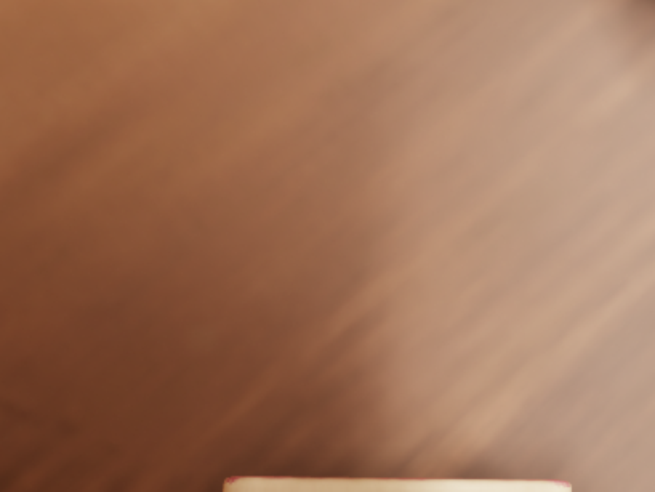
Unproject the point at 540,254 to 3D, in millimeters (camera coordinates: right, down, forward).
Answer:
(24, 1, 150)

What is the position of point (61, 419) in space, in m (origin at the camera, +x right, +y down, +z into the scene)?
(-0.029, 0.019, 0.149)

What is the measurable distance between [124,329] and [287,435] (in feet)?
0.071

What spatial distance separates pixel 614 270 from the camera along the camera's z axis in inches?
5.85

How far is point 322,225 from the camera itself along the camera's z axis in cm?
15.2

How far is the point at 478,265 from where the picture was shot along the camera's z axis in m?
0.150

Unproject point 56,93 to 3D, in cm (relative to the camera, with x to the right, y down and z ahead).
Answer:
(-3.1, -1.7, 15.8)

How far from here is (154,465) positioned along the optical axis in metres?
0.147

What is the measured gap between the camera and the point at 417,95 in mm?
155

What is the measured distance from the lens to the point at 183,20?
0.522 feet

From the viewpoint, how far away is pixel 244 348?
0.149 m

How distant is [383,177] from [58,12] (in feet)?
0.141

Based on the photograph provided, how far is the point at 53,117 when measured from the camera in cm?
15.7

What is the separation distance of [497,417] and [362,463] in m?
0.015

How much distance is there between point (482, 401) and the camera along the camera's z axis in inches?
5.75
